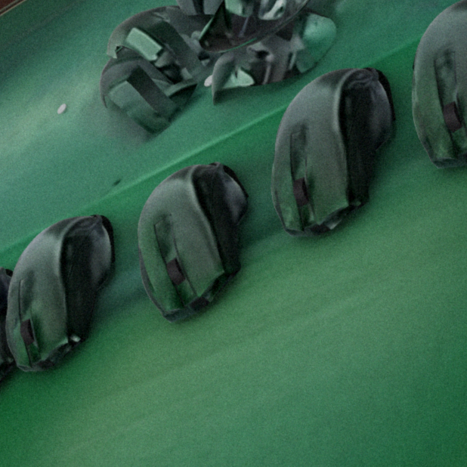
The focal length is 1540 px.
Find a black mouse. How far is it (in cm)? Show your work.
Position in the image: (83, 252)
Edges: (27, 371), (81, 216)
Size in pixels = sqrt((81 - 27)^2 + (371 - 216)^2) = 164 px
Real size: about 10.9 cm
Distance = focal length * real size / size in pixels = 1540 * 10.9 / 164 = 102.4 cm
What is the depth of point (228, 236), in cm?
91.0
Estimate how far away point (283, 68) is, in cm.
97.4
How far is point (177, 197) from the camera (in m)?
0.919
